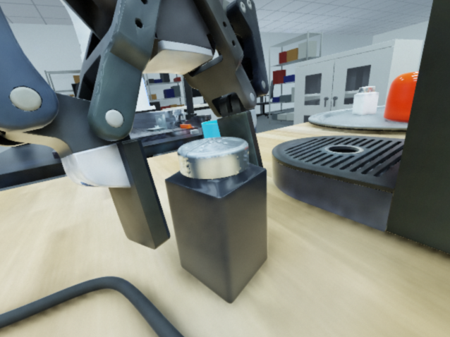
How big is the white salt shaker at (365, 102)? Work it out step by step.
Actual size ≈ 6.6 cm
Endpoints: (364, 114), (367, 86)
Size in pixels = √((367 − 364)² + (114 − 86)²) = 28 px
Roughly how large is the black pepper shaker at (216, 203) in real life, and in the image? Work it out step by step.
Actual size ≈ 7.0 cm
Endpoints: (214, 137), (219, 295)
Size in pixels = √((219 − 214)² + (295 − 137)²) = 158 px
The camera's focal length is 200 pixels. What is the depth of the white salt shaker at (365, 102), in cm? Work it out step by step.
Depth = focal length × actual size / size in pixels = 200 × 6.6 / 28 = 47.1 cm
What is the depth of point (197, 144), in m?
0.085
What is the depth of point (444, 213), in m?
0.093
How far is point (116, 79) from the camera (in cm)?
5.8
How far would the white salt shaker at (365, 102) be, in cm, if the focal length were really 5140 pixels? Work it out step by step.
Depth = focal length × actual size / size in pixels = 5140 × 6.6 / 28 = 1211.6 cm
